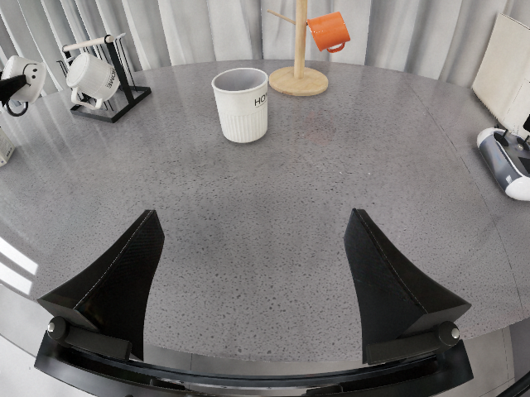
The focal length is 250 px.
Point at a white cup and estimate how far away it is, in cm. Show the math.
Pixel: (245, 85)
Edge pixels: (216, 105), (267, 105)
Size in pixels = 267 - 216 = 51 px
Physical size ≈ 7.4 cm
Distance = focal length * physical size / size in pixels = 250 * 7.4 / 51 = 36.3 cm
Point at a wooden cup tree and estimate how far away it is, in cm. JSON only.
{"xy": [316, 81], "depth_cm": 49.3}
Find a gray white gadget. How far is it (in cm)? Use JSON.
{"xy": [516, 173], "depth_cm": 27.7}
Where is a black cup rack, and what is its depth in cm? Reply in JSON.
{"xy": [116, 62], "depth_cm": 39.9}
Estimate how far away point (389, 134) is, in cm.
40.2
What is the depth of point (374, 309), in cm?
9.0
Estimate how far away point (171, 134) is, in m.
0.417
